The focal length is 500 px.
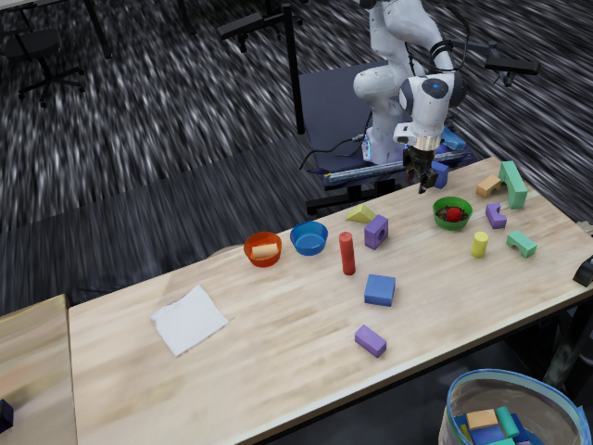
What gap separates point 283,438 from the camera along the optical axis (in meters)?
2.134

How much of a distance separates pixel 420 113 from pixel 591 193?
217.5 cm

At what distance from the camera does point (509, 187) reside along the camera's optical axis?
5.182 feet

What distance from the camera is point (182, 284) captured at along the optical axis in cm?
151.0

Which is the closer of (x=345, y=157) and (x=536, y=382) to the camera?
(x=536, y=382)

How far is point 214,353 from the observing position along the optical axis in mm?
1324

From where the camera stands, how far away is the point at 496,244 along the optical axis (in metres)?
1.483

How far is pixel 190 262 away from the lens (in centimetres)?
293.1

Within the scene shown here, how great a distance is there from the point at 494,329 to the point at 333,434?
3.641ft

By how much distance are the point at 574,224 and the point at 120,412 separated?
1.387 m

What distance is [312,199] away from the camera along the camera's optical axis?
125.81 inches

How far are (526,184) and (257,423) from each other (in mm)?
1151

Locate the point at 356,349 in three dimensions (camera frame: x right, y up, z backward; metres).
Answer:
(0.155, -0.328, -1.286)

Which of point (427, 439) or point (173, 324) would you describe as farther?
point (427, 439)

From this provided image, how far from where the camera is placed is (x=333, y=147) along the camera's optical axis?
2.030m

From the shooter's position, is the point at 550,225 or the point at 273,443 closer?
the point at 550,225

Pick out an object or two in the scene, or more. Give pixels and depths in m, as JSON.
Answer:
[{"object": "white paper sheet", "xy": [195, 325], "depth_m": 1.390}, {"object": "purple arch block", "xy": [495, 215], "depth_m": 1.514}, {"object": "black tape dispenser", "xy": [586, 275], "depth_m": 1.320}, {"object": "yellow triangle block", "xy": [365, 214], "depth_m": 1.581}, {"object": "blue bowl", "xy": [302, 234], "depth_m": 1.591}, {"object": "blue block", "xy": [381, 285], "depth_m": 1.375}]

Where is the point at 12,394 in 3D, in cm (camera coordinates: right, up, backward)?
(-74.5, -45.1, -130.0)
